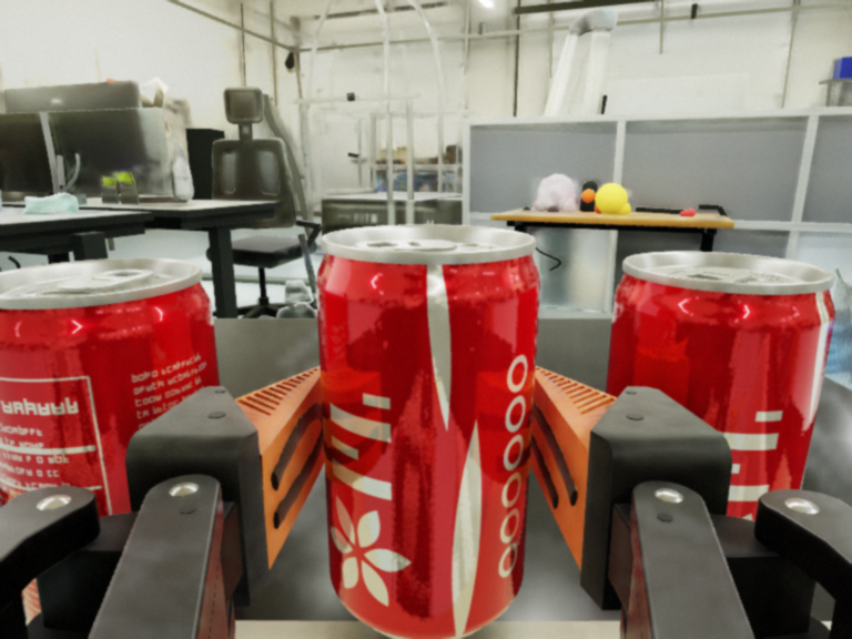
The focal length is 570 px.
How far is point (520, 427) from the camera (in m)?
0.138
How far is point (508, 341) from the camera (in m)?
0.127
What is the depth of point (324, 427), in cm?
14.5
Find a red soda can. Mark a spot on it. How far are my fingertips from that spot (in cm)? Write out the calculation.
Where the fingertips would meet: at (427, 410), depth ≈ 17.1 cm
Red soda can: at (469, 321), depth ≈ 12.0 cm
Forward = object depth - fingertip depth = 12.0 - 17.1 = -5.1 cm
Right of the fingertips ≈ 0.9 cm
Down from the fingertips ≈ -2.7 cm
Straight-line distance = √(forward² + right² + down²) = √((-5.1)² + 0.9² + (-2.7)²) = 5.8 cm
